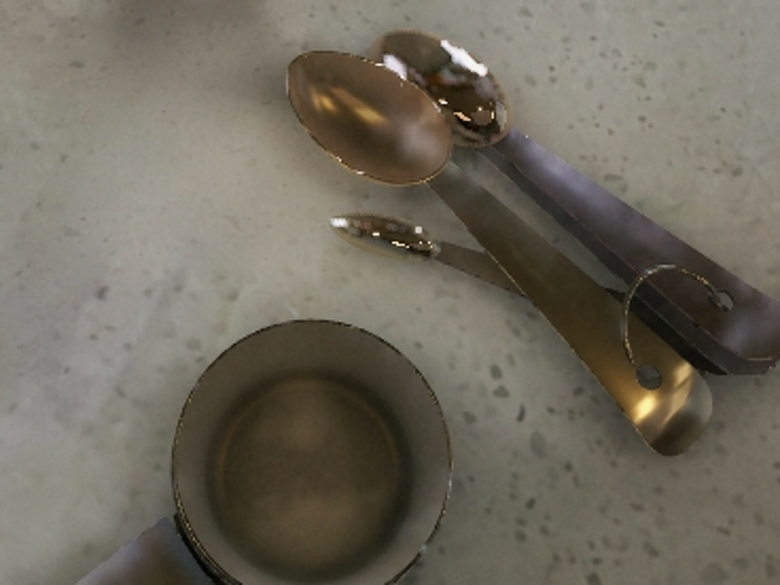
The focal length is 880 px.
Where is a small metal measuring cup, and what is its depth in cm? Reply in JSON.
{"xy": [316, 437], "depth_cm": 20.0}
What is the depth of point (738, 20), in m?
0.275
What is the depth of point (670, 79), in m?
0.263
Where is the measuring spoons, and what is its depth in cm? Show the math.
Location: (410, 94)
Edges: (295, 57), (707, 385)
Size in the image = √((707 - 295)² + (385 - 57)²) = 527 px
True size ≈ 13.5 cm
Distance = focal length · true size / size in the image = 880 · 13.5 / 527 = 22.5 cm
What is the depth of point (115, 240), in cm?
23.4
